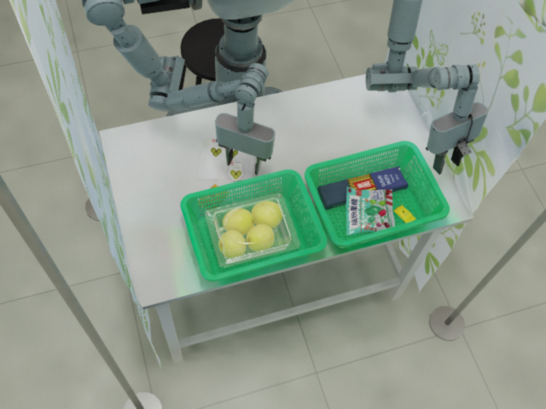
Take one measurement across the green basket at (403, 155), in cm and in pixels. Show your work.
Real span ≈ 35.4 cm
Opposite edges: (318, 209), (433, 175)
Span in the image = sqrt((433 - 318)^2 + (209 - 175)^2) = 120 px
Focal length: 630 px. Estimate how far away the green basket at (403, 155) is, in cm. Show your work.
Distance from the camera = focal length * real span / span in the image = 630 * 35.4 / 120 = 185.8 cm
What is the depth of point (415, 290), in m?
2.546
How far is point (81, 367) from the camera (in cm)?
232.8
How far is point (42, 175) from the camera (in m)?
2.714
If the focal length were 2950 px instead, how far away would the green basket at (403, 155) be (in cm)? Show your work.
Distance from the camera = focal length * real span / span in the image = 2950 * 35.4 / 120 = 870.2 cm
